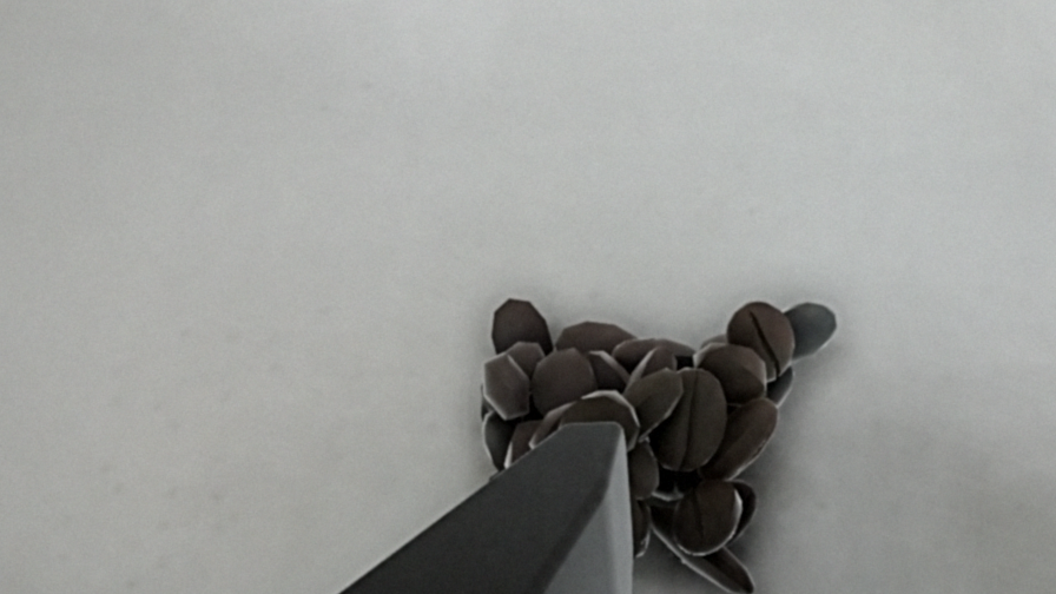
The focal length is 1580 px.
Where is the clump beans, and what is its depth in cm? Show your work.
Pixel: (685, 395)
Edges: (490, 359), (765, 445)
Apparent span = √((765 - 490)² + (445 - 359)²) = 288 px
Physical span ≈ 2.9 cm
Distance = focal length · physical span / apparent span = 1580 · 2.9 / 288 = 15.9 cm
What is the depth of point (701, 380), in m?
0.15
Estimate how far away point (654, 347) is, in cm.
16.3
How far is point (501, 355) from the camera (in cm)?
15.9
